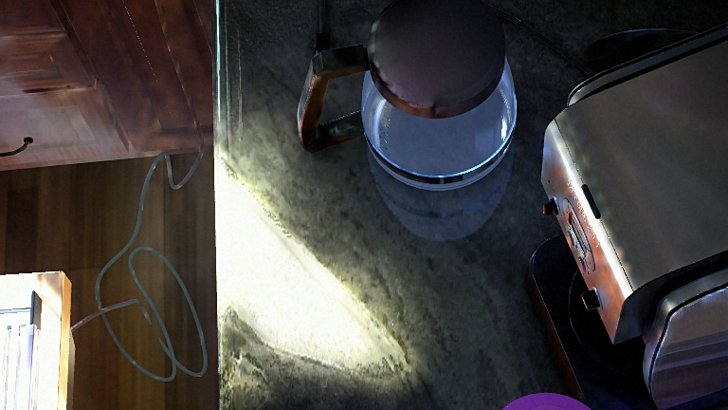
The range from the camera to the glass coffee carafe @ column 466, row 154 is one hundred thirty-three centimetres.
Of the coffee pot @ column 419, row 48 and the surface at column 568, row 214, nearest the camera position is the surface at column 568, row 214.
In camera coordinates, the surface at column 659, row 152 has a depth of one hundred two centimetres.
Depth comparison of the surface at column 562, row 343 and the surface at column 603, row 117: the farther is the surface at column 562, row 343.
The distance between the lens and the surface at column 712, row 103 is one hundred two centimetres.
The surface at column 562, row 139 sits one hundred five centimetres from the camera.
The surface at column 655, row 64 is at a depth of one hundred six centimetres.
